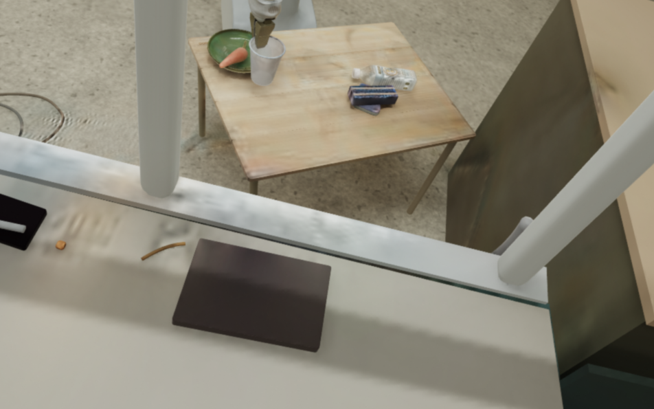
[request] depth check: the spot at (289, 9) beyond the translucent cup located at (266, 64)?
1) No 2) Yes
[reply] 2
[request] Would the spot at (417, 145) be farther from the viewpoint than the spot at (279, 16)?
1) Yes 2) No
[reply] 2
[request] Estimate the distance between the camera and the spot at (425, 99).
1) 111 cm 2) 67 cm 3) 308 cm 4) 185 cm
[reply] 4
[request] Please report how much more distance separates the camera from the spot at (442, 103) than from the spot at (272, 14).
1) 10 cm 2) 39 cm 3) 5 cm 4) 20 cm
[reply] 2
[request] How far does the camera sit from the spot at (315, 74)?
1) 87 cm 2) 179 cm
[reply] 2
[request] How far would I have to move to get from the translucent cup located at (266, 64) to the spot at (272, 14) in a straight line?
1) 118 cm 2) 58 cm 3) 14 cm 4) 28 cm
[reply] 3
